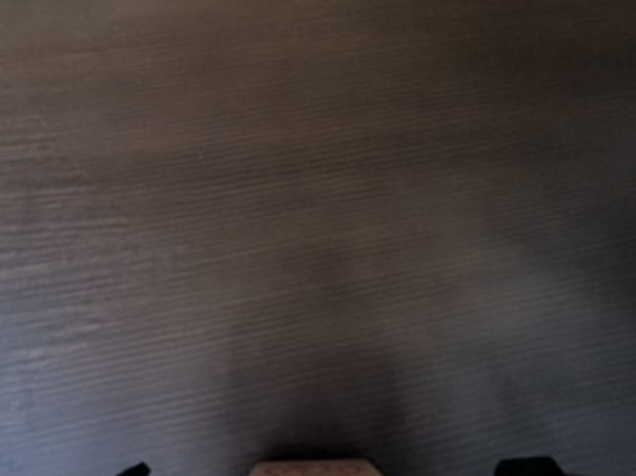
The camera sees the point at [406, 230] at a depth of 12.6cm.
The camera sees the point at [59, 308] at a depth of 11.2cm.
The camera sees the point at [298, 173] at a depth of 13.4cm.
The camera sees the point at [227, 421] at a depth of 10.2cm.
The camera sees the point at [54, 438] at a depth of 9.8cm.
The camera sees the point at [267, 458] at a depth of 9.9cm.
